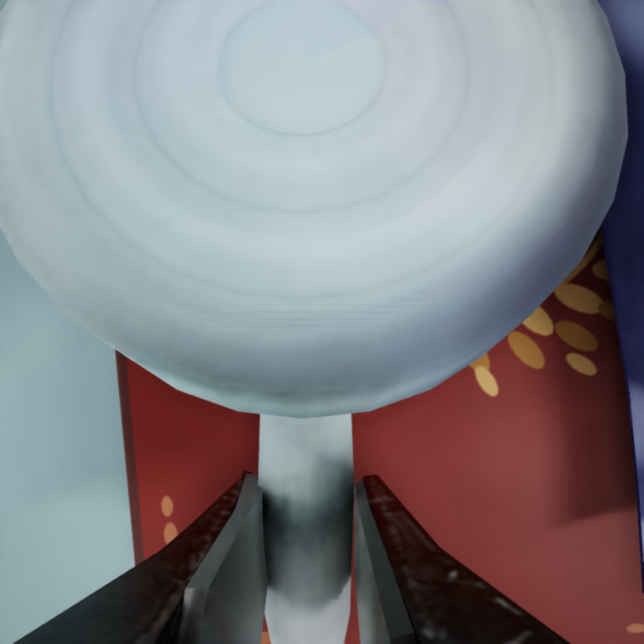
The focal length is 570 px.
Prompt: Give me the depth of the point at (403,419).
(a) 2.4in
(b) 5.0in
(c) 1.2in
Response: b

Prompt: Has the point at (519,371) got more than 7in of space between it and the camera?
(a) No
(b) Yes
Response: a

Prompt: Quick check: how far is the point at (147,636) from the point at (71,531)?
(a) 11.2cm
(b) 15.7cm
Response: b

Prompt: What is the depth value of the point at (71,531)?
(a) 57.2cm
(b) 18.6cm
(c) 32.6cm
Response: b

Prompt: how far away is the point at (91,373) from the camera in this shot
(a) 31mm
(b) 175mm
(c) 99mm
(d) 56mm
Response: b

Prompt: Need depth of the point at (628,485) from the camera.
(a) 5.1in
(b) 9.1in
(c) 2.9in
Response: a

